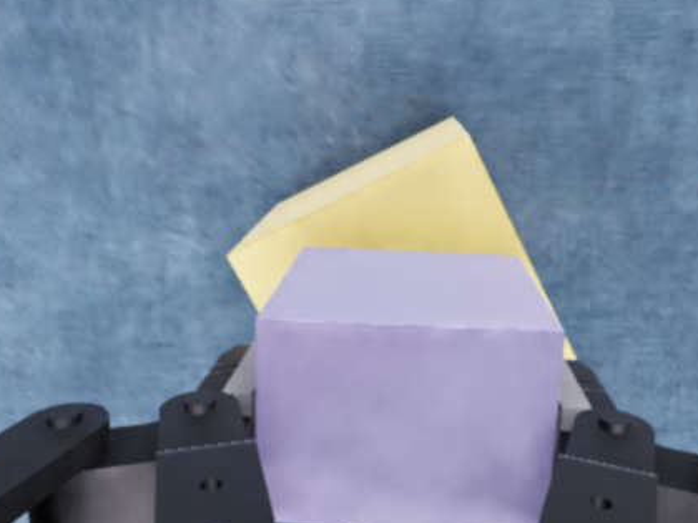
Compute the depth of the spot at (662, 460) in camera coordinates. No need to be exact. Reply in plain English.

11 cm from the camera.

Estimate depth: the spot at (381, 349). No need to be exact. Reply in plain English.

It's about 11 cm away.

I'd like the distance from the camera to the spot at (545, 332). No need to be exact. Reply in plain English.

The camera is 11 cm from the spot at (545, 332).

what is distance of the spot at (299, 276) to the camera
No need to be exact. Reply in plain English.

Estimated at 14 cm.

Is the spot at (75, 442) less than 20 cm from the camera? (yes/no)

Yes

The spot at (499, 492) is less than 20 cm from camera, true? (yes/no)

Yes

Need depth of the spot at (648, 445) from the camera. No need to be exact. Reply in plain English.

I'd say 10 cm.

